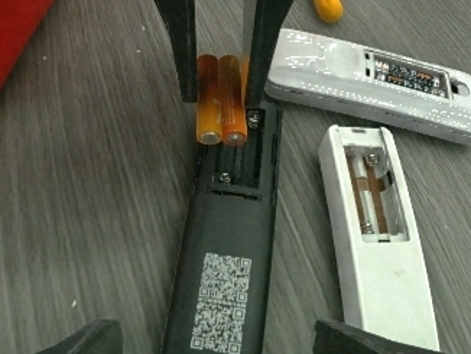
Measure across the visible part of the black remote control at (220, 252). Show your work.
Physical size ≈ 3.9 cm
Endpoints: (179, 247), (271, 260)
Apparent size = sqrt((271 - 179)^2 + (260 - 247)^2) = 93 px
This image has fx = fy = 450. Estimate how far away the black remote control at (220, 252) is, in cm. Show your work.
Depth = focal length * physical size / apparent size = 450 * 3.9 / 93 = 18.9 cm
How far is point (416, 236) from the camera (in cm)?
18.1
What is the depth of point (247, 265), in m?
0.182
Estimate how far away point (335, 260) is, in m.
0.199
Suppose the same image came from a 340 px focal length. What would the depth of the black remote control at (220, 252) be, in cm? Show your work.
Depth = focal length * physical size / apparent size = 340 * 3.9 / 93 = 14.3 cm
